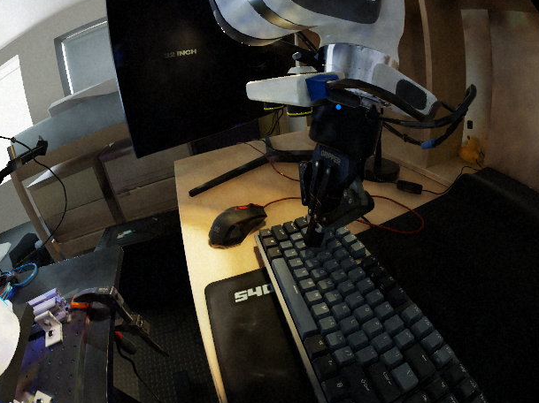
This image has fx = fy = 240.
1. I'd like to know the width of the black mouse at pixel (x=236, y=231). (in cm)
Around 5.8 centimetres.
2. What's the depth of the black mouse at pixel (x=236, y=231) in this frame? (in cm)
Around 38.3 centimetres.
